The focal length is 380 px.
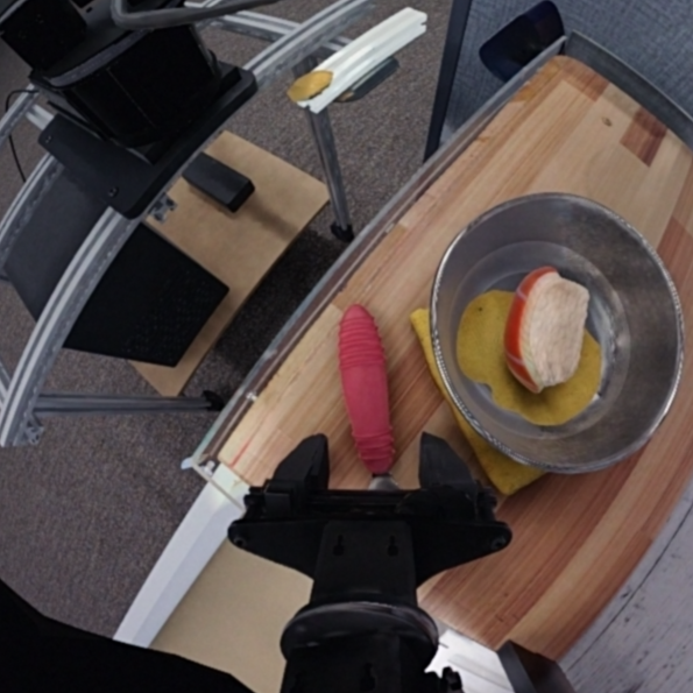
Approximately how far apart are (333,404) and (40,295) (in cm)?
37.7

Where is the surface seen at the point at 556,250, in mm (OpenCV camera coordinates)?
(106, -51, 172)

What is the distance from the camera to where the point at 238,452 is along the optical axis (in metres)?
0.194

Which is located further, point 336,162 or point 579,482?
point 336,162

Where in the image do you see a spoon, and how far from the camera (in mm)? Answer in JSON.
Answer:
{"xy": [365, 347], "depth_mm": 182}

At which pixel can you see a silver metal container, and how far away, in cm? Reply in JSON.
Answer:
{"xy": [616, 278], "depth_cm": 15.6}

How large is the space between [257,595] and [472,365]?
0.882 ft

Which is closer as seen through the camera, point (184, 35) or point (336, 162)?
point (184, 35)

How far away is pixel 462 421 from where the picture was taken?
17.4 centimetres

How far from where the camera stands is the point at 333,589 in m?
0.084

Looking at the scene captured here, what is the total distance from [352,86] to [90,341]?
0.369m

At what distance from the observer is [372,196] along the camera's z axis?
77.5cm

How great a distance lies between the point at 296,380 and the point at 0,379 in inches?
11.81

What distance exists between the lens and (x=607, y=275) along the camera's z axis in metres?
0.160

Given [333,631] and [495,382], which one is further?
[495,382]

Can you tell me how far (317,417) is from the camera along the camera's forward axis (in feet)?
0.629

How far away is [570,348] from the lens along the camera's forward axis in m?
0.148

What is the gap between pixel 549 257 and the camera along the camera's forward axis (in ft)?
0.579

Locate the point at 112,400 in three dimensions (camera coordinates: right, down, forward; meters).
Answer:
(-0.283, 0.057, 0.399)
